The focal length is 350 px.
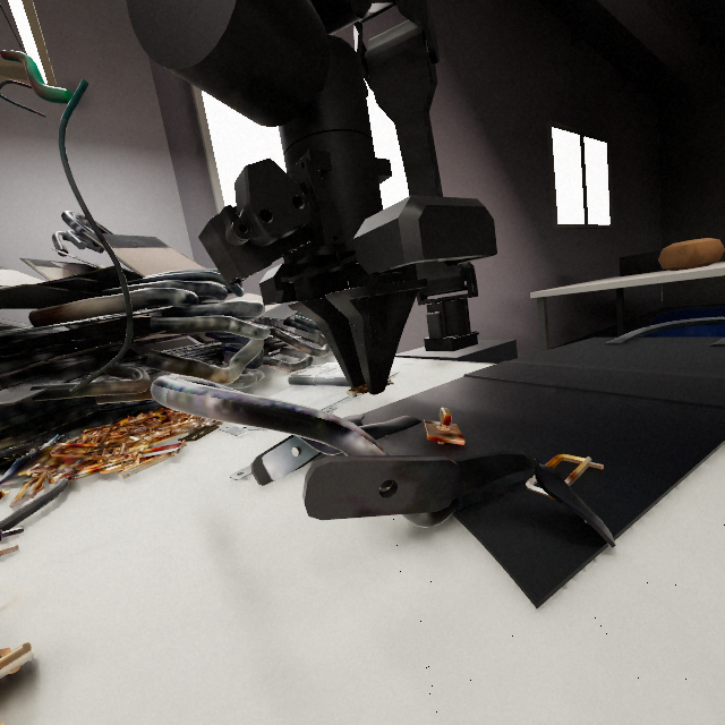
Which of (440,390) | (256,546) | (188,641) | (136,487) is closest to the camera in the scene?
(188,641)

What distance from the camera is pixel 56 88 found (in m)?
0.295

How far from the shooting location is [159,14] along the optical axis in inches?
5.10

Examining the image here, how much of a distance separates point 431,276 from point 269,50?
1.290 ft

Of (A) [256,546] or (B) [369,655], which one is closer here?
(B) [369,655]

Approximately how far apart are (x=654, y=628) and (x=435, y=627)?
5.0 cm

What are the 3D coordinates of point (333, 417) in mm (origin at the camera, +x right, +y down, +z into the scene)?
(-9, 17, 105)

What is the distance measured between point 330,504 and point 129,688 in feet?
0.210

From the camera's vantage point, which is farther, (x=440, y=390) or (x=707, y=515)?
(x=440, y=390)

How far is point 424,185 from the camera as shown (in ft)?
1.493

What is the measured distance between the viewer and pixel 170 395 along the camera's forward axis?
0.100 metres

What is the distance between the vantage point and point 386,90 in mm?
405

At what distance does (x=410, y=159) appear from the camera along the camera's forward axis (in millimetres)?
443

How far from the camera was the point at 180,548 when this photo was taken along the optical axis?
0.457 feet

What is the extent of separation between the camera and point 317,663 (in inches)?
3.34

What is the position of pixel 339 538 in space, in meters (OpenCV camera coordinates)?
(-0.009, 0.066, 0.130)

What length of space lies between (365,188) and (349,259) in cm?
4.4
